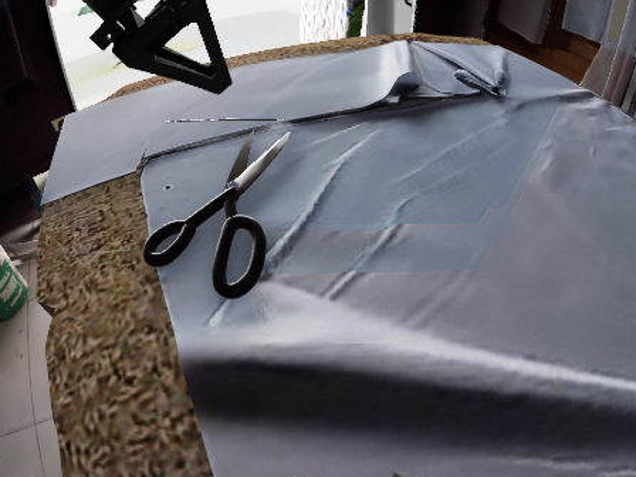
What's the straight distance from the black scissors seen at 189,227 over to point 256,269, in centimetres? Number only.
8
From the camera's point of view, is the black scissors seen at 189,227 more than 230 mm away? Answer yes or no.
Yes.
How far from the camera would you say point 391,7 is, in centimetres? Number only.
155
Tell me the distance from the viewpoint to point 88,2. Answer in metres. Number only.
0.17
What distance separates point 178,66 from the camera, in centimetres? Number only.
22
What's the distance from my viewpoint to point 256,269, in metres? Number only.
0.29
